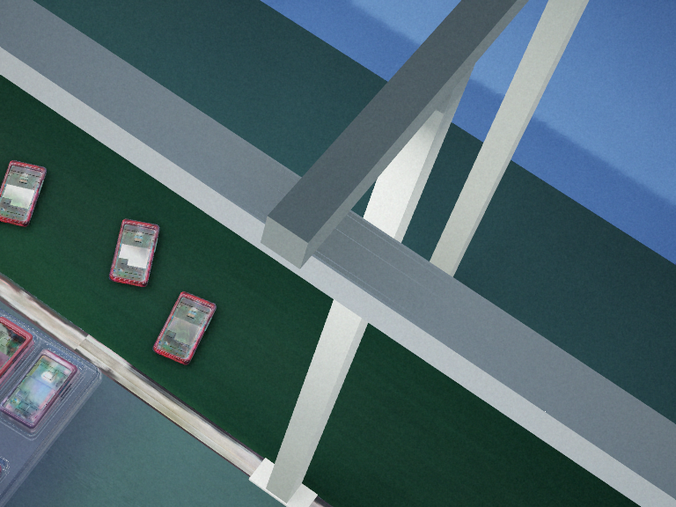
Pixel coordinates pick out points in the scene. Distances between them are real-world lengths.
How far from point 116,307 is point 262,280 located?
25.2 centimetres

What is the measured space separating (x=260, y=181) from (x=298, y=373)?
1.10 meters

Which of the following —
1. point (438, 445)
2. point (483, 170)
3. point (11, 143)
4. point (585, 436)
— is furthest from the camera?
point (11, 143)

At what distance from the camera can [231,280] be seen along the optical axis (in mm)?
2295

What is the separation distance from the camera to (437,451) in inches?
86.39

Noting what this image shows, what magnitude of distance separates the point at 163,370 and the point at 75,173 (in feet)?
1.33

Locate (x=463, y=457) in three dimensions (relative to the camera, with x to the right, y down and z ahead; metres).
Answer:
(0.203, 0.330, 2.197)

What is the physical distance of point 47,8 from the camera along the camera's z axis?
99.60 inches

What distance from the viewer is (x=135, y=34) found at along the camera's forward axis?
8.316 feet

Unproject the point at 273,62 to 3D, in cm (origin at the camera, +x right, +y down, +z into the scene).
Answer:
(-12.2, -36.2, 256.1)

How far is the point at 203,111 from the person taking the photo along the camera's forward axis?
246.9 cm

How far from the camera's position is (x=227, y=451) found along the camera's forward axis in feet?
6.96

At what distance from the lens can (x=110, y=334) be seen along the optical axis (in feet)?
7.21

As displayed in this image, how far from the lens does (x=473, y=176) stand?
202.7cm

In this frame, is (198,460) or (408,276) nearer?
(408,276)

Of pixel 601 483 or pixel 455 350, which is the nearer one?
pixel 455 350

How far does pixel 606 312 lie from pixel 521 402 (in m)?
1.35
